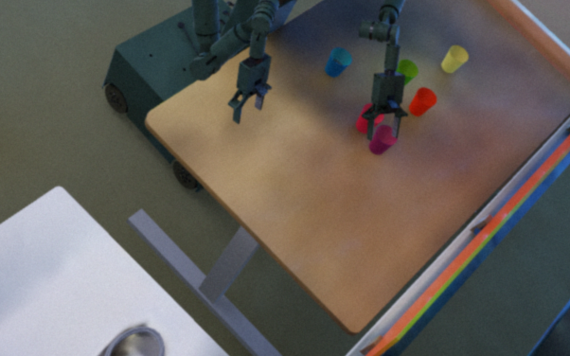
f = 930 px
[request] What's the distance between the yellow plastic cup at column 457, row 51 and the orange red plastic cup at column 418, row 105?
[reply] 0.34 m
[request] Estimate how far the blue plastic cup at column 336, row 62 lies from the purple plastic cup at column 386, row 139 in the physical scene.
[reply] 0.31 m
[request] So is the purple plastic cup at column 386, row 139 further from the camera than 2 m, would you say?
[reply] yep
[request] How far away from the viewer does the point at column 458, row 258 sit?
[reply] 2.79 m
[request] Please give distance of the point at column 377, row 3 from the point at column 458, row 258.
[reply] 1.12 m
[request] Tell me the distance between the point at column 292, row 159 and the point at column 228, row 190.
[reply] 0.26 m
